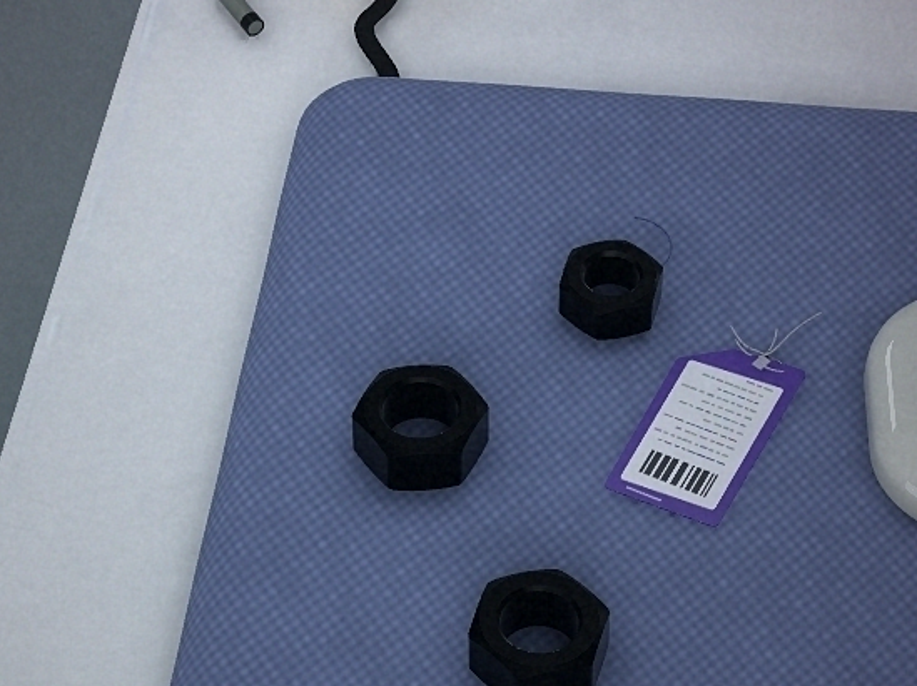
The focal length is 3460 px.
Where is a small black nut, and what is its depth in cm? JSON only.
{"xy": [592, 306], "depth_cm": 160.9}
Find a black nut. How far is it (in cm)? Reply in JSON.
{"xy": [463, 408], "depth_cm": 156.1}
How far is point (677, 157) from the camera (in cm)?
170.4
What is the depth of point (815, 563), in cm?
153.3
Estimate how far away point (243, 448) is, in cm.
158.8
